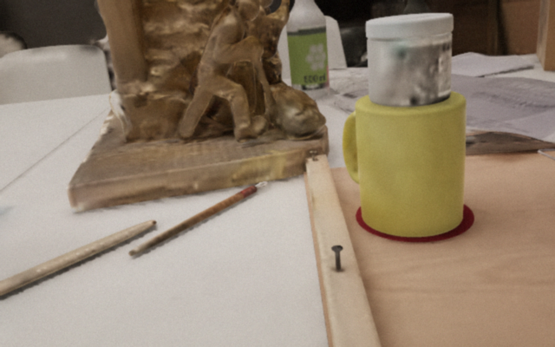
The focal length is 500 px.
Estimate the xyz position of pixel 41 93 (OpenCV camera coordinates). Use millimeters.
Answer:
(-780, -265, 1653)

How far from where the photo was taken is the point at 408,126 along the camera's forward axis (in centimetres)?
33.9

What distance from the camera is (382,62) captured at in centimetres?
34.3

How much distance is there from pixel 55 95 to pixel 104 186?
4.340ft

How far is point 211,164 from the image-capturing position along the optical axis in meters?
0.50

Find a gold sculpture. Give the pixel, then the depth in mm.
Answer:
(159, 141), 600 mm

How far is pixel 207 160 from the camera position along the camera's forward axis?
51.4 cm

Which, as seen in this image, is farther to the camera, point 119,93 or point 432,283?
point 119,93

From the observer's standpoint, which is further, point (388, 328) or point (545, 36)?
point (545, 36)

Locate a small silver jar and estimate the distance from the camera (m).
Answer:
(406, 62), 0.334 m

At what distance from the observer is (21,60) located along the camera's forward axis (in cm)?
165.5

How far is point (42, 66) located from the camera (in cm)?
165.6

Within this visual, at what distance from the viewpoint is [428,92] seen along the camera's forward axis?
1.117 feet

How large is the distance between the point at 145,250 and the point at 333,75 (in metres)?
0.67

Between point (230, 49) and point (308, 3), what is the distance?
0.34 m

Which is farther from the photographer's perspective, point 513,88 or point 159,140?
point 513,88

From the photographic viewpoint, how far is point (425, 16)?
34.0 cm

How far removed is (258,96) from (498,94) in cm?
32.6

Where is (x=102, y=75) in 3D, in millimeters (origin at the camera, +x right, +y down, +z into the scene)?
(-563, -314, 1614)

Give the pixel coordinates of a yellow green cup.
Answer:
(401, 160)
